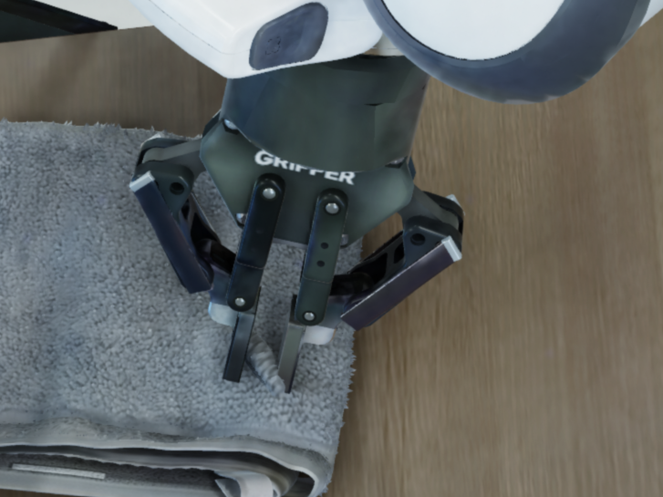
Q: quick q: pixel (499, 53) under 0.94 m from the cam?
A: Yes
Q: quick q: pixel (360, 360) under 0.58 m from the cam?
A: No
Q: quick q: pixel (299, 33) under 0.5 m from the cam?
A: No
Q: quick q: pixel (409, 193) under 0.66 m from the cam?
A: No
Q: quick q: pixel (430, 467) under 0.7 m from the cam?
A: No
